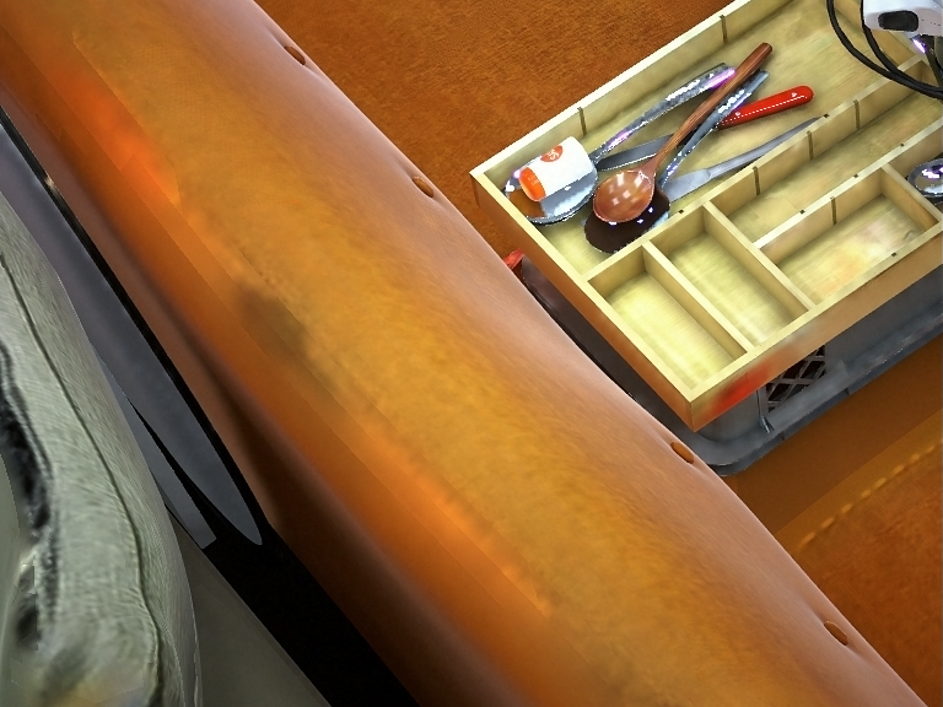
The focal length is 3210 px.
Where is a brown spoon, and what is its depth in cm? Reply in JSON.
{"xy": [626, 205], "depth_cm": 263.6}
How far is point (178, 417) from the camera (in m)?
2.749
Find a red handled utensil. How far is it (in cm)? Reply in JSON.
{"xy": [743, 117], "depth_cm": 268.2}
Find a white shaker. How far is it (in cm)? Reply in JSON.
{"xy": [565, 162], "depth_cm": 263.0}
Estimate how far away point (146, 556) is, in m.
2.028
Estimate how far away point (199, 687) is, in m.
2.235
